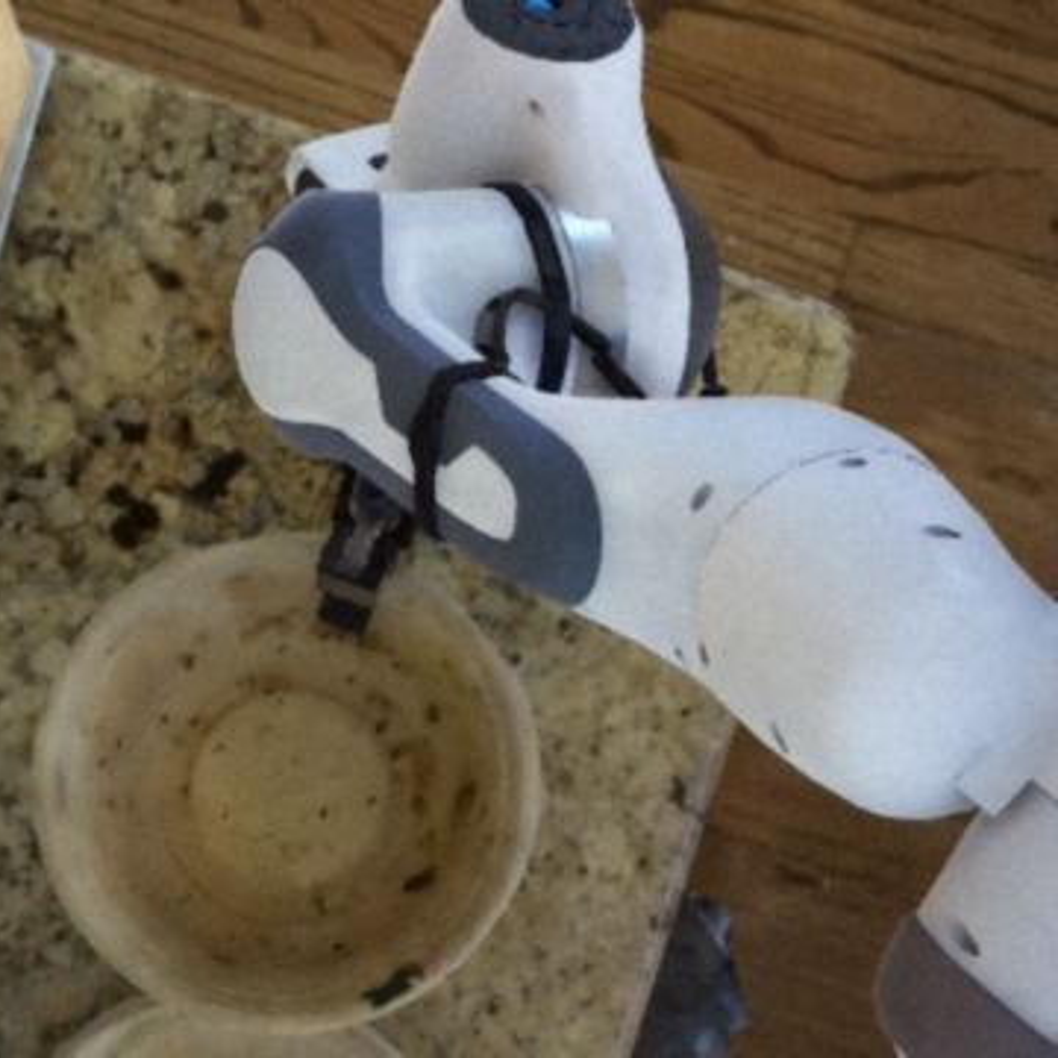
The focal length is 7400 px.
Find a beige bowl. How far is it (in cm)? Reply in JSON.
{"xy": [283, 897], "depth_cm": 308.4}
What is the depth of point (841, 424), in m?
2.586
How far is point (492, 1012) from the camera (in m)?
3.165
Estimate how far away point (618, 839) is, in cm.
317.0
